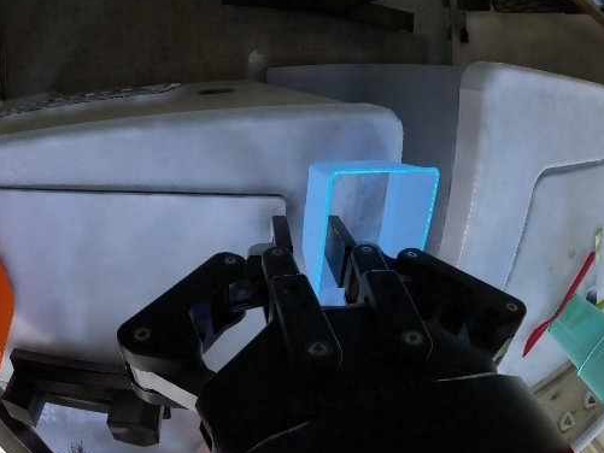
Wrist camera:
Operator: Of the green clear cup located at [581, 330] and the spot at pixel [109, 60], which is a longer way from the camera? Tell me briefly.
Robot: The spot at pixel [109, 60] is the more distant one.
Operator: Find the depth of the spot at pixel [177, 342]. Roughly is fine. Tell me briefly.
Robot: 3 inches.
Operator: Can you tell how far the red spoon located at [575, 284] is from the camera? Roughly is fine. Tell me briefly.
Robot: Roughly 12 inches from the viewpoint.
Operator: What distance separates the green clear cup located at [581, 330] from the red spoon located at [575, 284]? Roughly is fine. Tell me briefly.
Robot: My estimate is 2 inches.
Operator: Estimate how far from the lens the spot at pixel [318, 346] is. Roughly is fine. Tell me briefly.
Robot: Close to 3 inches.
